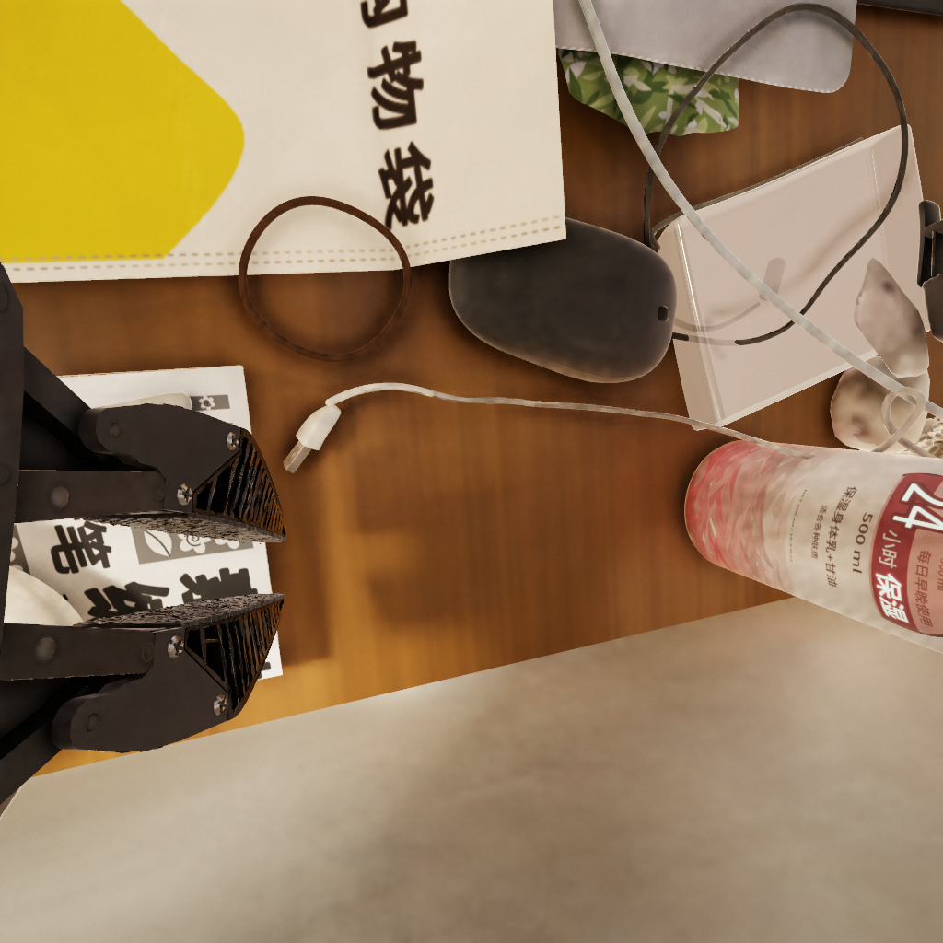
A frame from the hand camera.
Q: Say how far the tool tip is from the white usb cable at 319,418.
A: 6.1 centimetres
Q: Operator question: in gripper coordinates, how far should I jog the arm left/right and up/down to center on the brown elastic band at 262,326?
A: 1.4 centimetres left and 9.2 centimetres up
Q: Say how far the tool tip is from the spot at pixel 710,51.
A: 26.1 centimetres
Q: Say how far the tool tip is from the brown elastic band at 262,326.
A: 9.3 centimetres
